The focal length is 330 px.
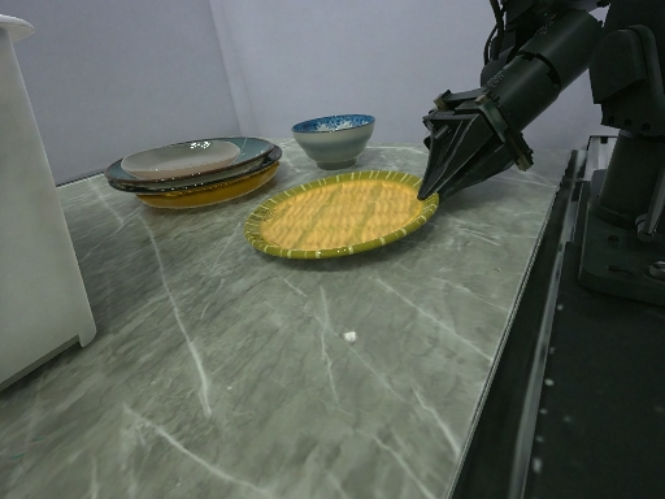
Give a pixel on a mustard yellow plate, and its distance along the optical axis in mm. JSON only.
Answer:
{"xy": [211, 194], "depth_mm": 386}

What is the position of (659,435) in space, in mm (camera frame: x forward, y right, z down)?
(128, 126, 72)

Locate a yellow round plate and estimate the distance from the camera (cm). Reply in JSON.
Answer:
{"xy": [344, 212], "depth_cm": 32.3}

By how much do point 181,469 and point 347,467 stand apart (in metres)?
0.070

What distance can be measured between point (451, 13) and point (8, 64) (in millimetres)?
568

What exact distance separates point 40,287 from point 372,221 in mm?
230

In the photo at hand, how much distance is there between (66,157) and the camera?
59.4cm

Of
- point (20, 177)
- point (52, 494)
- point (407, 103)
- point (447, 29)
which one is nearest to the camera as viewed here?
point (52, 494)

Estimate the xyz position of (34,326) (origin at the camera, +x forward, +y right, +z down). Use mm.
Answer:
(184, -164, 43)

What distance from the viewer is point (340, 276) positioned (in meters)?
0.249

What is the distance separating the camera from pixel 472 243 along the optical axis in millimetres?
268

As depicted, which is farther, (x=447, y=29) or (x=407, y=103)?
(x=407, y=103)

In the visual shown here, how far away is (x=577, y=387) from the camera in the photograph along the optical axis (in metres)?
0.149

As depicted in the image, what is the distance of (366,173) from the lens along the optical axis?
37.8cm

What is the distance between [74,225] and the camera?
1.332 ft

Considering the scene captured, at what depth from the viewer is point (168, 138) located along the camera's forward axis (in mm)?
729

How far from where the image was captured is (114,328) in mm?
226

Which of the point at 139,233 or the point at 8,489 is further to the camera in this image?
the point at 139,233
